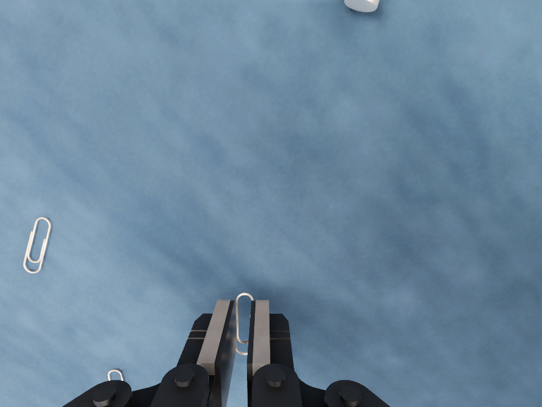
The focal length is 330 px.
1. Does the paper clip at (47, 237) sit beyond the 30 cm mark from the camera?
no
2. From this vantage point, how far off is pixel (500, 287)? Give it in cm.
14.9 cm
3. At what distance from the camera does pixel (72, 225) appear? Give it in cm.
14.3 cm
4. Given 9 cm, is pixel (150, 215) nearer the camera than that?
no
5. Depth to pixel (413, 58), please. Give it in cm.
12.6 cm
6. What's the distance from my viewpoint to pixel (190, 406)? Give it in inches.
3.1 in
